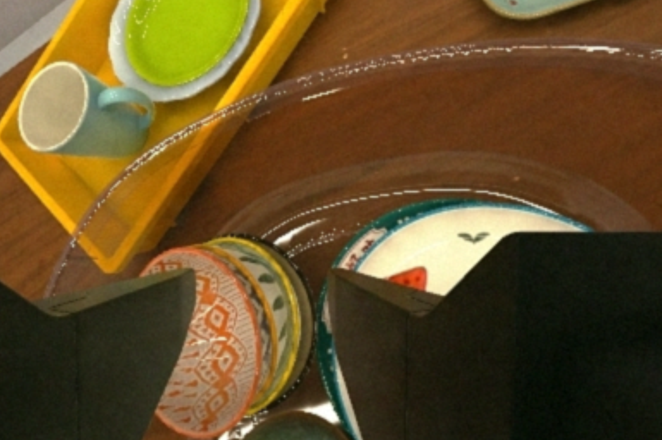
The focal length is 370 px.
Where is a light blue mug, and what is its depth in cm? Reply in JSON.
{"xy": [55, 114], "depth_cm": 38.0}
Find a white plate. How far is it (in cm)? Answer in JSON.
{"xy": [114, 50], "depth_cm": 41.1}
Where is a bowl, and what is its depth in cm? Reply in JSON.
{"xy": [260, 275], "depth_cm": 24.7}
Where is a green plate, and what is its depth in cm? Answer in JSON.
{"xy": [186, 45], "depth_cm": 39.2}
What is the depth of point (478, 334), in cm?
3.6
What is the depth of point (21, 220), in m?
0.476
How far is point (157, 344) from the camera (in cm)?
7.5
